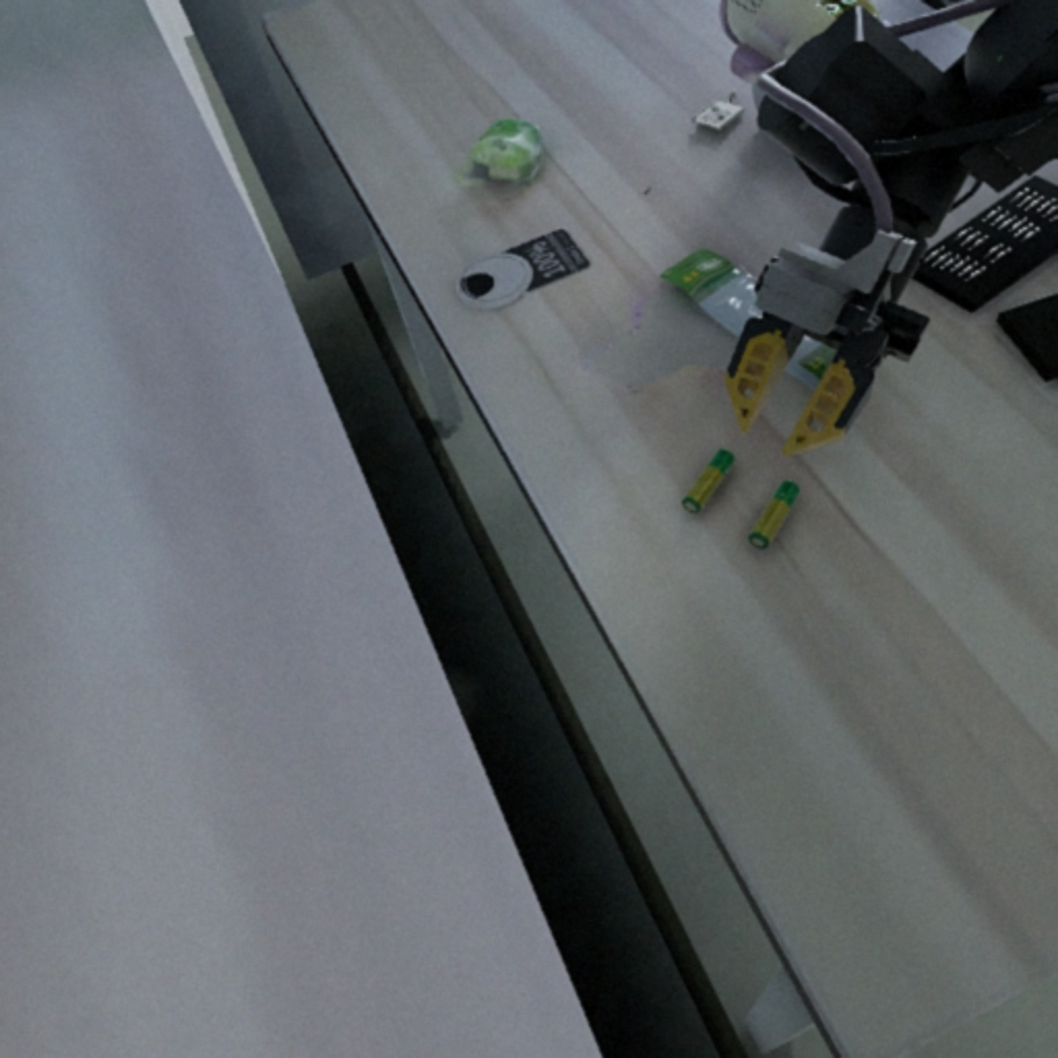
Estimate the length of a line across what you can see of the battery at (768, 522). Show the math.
Real size: about 5.0 cm
Edge pixels: (754, 547), (793, 483)
Size in the image = sqrt((793 - 754)^2 + (547 - 483)^2) = 75 px
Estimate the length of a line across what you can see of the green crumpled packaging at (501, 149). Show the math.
Real size: about 7.0 cm
Edge pixels: (471, 149), (543, 149)
Size in the image = 543 - 471 = 72 px
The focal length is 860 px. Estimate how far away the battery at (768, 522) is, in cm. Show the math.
Distance from the camera = focal length * real size / size in the image = 860 * 5.0 / 75 = 57.3 cm
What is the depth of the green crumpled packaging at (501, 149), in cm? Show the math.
Distance from the camera = focal length * real size / size in the image = 860 * 7.0 / 72 = 83.6 cm
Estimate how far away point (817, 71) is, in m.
0.46
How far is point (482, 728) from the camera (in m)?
1.28
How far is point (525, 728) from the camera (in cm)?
127.1
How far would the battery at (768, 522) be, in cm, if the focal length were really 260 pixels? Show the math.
Distance from the camera = focal length * real size / size in the image = 260 * 5.0 / 75 = 17.3 cm
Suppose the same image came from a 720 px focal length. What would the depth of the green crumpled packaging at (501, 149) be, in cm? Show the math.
Distance from the camera = focal length * real size / size in the image = 720 * 7.0 / 72 = 70.0 cm
